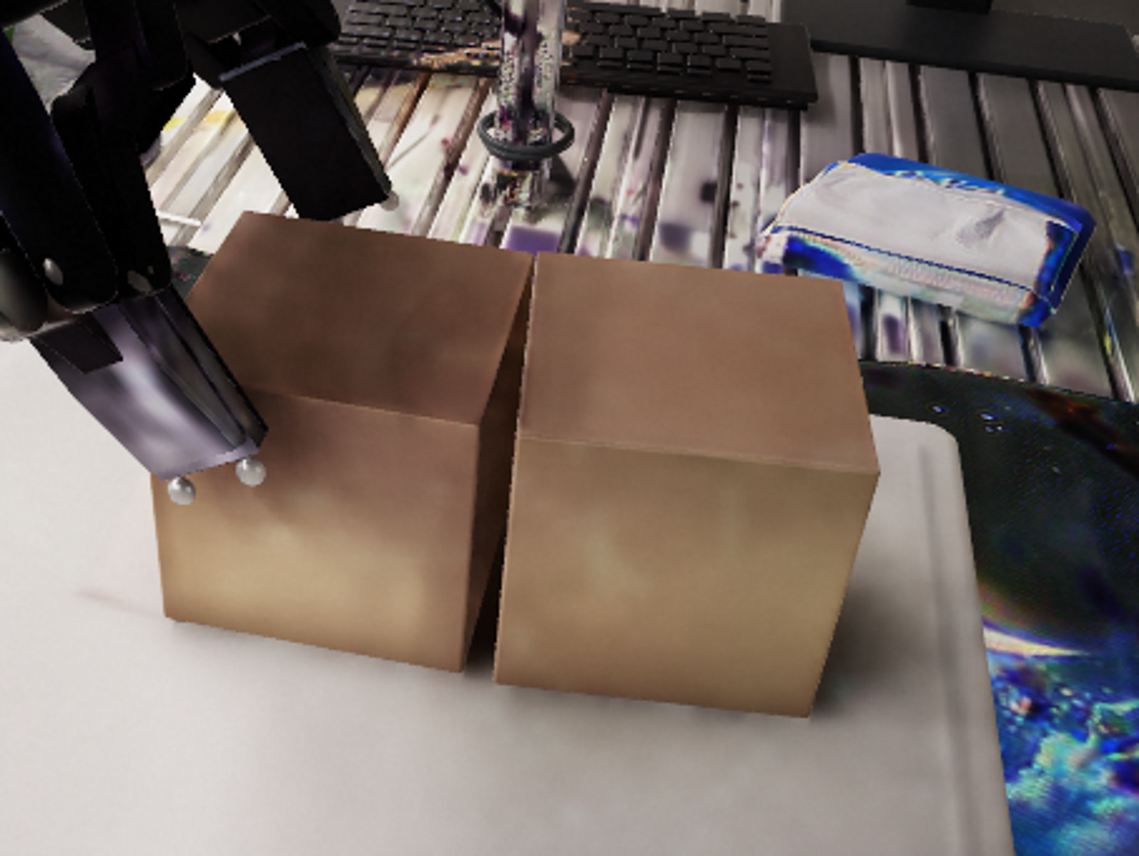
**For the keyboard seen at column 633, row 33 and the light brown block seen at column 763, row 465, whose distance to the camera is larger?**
the keyboard

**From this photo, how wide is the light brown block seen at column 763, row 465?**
58 mm

